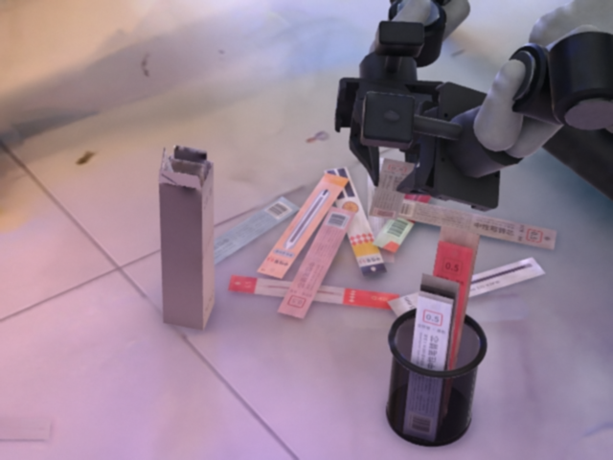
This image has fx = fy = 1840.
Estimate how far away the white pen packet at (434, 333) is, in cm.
168.2
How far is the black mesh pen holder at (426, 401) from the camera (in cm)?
168.8
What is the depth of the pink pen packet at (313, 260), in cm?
198.2
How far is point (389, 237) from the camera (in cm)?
193.5
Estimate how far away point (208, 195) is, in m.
1.746
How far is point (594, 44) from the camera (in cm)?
143.5
